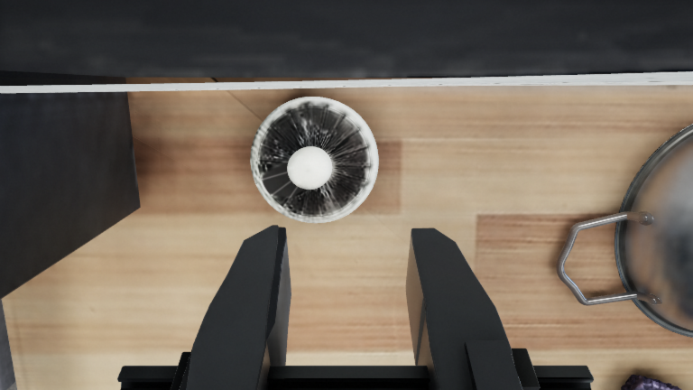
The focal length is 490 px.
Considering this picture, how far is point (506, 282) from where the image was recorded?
0.667 feet

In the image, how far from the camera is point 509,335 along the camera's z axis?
0.209 m

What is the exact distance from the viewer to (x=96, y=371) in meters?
0.208

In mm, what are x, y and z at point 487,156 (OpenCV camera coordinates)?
(56, -15, 192)

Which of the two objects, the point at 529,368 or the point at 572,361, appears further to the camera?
the point at 572,361

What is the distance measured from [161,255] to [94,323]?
0.042 meters

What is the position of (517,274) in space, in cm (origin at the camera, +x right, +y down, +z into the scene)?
(7.1, 3.3, 20.3)

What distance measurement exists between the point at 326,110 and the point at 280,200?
36mm

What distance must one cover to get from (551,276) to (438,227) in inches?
2.08

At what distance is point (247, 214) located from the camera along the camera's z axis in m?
0.195

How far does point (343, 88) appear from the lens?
0.608ft

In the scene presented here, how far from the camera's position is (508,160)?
0.192 metres

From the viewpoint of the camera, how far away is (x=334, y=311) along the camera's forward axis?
8.06 inches

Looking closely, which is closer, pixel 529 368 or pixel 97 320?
pixel 529 368

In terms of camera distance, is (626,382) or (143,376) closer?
(143,376)

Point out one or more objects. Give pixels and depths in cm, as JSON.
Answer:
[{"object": "silver metal wok", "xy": [649, 211], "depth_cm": 18.8}]

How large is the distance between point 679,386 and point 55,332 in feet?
0.887

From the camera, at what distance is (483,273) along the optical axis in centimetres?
20.2
